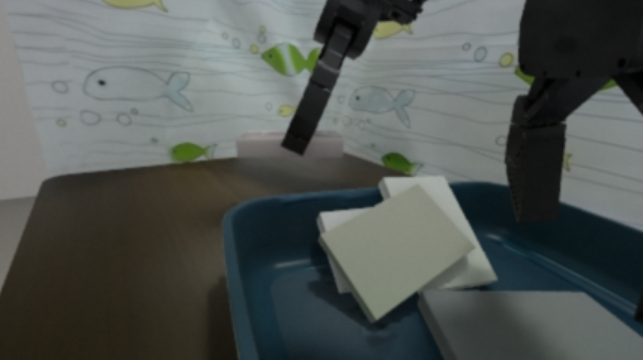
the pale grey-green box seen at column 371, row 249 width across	7.6 cm
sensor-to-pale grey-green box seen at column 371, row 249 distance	24.1 cm
